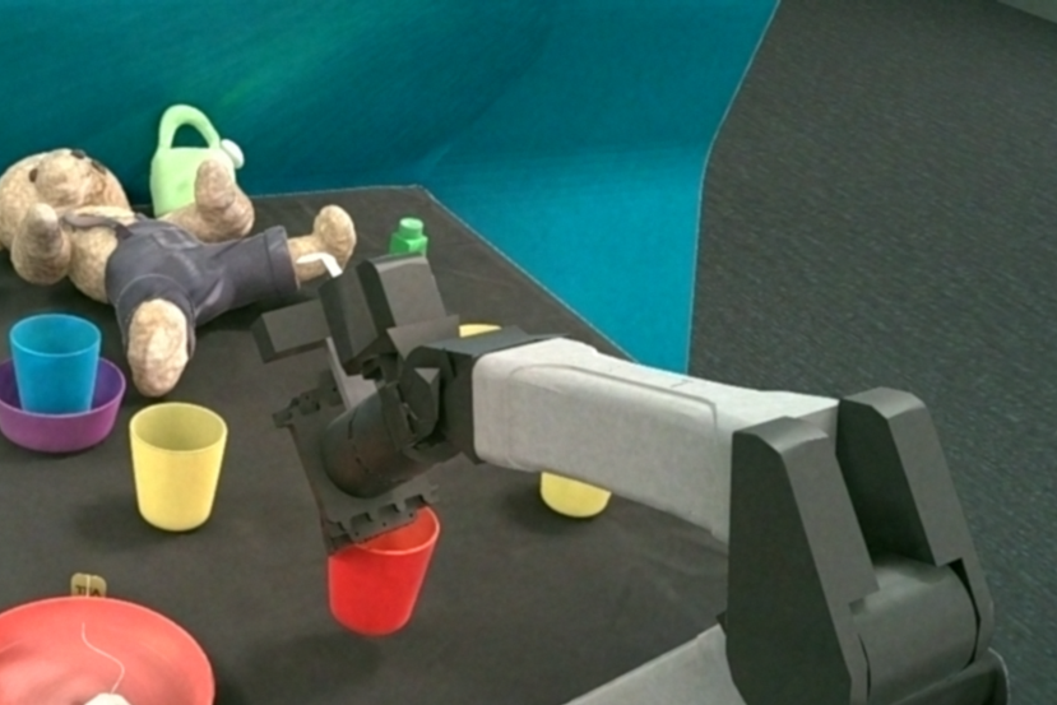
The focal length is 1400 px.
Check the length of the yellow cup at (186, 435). about 4.1 in
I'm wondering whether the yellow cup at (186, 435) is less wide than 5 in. yes
